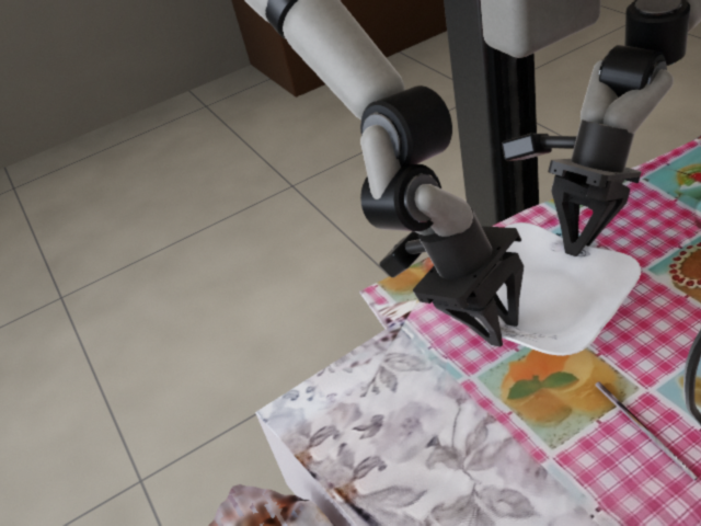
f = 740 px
[INFO] the thin grey rod seen at <631, 418> depth (from camera): 0.70 m.
[INFO] estimated 3D distance, the thin grey rod seen at <631, 418> to pixel <501, 22>: 0.60 m.
[INFO] pixel <55, 312> depth estimate: 2.21 m.
